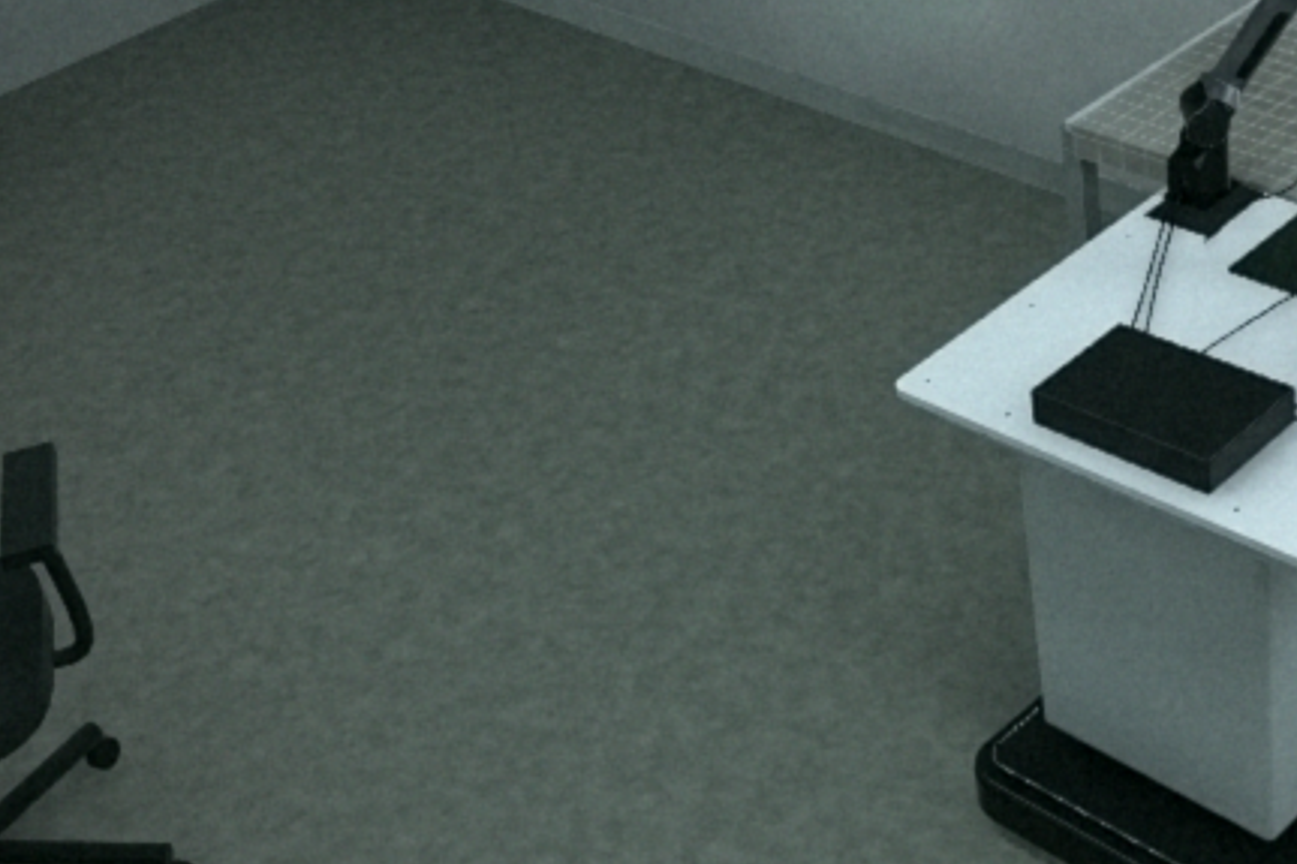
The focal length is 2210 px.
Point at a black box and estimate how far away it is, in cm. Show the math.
Pixel: (1211, 425)
Endpoints: (1062, 365), (1266, 447)
Apparent size = √((1266 − 1062)² + (447 − 365)²) = 220 px
True size ≈ 28.9 cm
Distance from the camera = focal length × true size ÷ apparent size = 2210 × 28.9 ÷ 220 = 290.3 cm
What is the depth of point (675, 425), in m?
4.253
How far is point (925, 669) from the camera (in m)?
3.604
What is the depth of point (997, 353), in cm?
298.9
